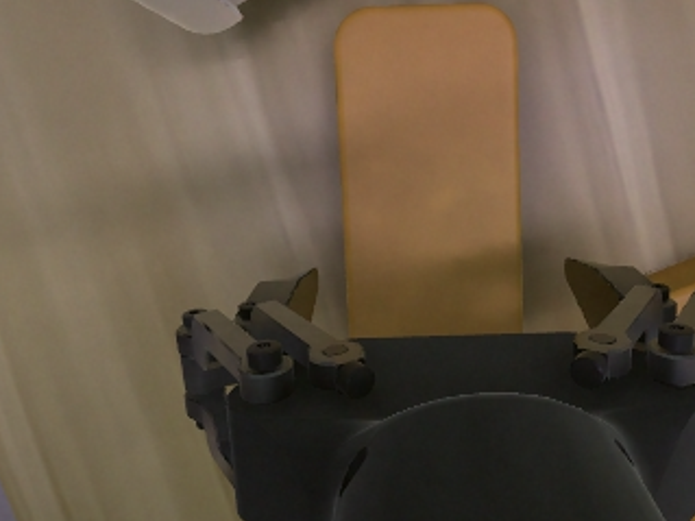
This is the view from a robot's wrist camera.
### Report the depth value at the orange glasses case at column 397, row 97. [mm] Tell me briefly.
About 226 millimeters.

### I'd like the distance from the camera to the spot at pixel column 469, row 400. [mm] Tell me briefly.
It's roughly 91 millimeters from the lens.

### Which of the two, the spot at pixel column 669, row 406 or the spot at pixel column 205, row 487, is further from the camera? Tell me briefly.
The spot at pixel column 205, row 487, it's more distant.

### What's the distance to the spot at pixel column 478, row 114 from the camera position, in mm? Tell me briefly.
I'd say 225 millimeters.

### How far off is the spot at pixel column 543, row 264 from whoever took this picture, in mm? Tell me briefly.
Somewhere near 265 millimeters.

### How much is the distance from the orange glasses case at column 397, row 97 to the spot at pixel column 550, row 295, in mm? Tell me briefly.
Around 109 millimeters, point to point.

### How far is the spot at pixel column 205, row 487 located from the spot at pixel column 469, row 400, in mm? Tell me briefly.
Looks like 233 millimeters.

